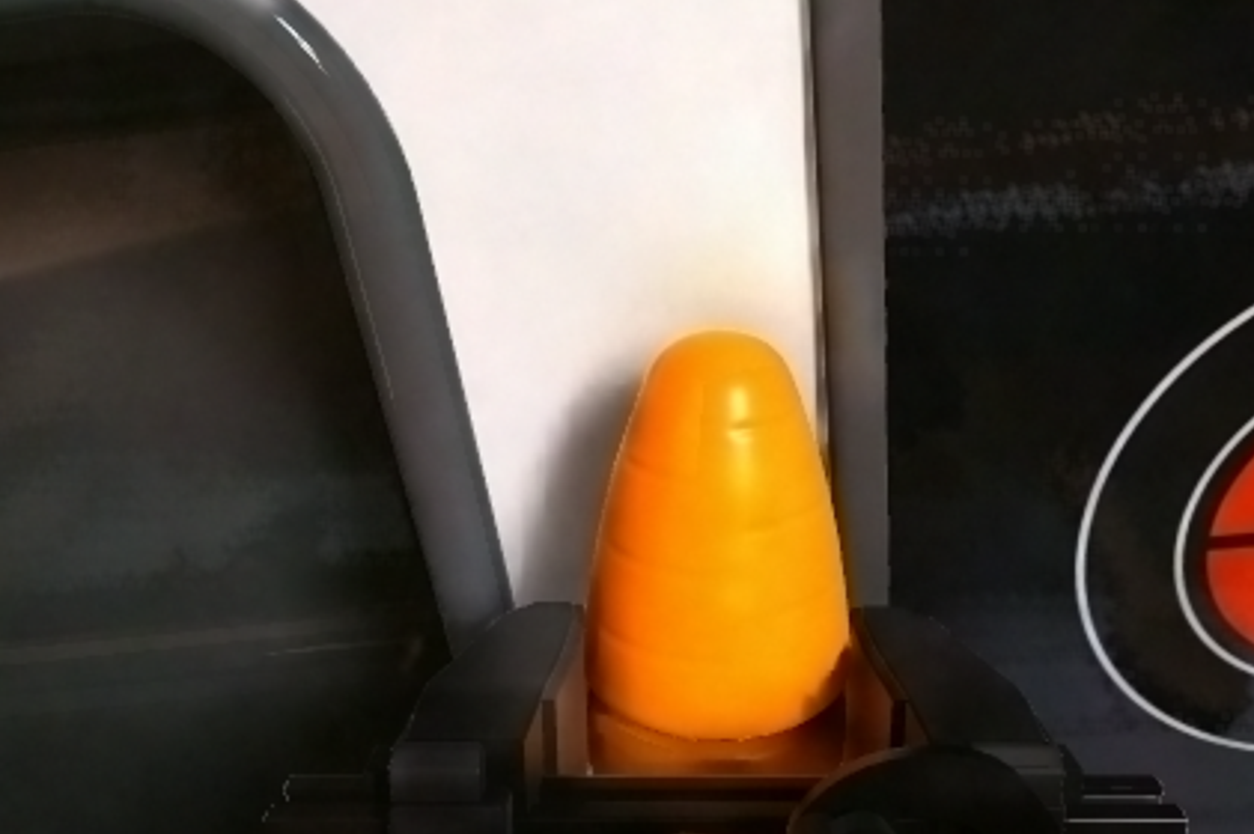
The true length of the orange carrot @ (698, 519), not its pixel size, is 5.0 cm.
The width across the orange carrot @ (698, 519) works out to 3.0 cm.
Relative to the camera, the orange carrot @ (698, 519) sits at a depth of 13.8 cm.
